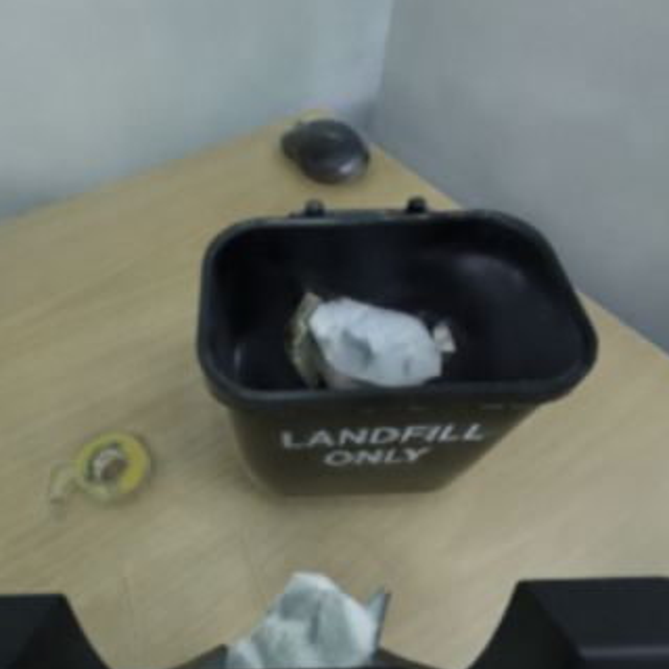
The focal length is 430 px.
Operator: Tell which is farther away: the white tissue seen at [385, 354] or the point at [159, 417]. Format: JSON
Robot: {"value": "point at [159, 417]"}
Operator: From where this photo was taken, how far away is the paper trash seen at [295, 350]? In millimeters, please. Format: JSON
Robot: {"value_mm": 280}
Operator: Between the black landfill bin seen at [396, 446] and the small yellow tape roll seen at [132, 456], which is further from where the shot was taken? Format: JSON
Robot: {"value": "small yellow tape roll"}
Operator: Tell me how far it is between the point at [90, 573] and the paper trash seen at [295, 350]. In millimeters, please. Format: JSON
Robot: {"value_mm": 217}
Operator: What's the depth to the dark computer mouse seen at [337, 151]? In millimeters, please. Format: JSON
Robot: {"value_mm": 577}
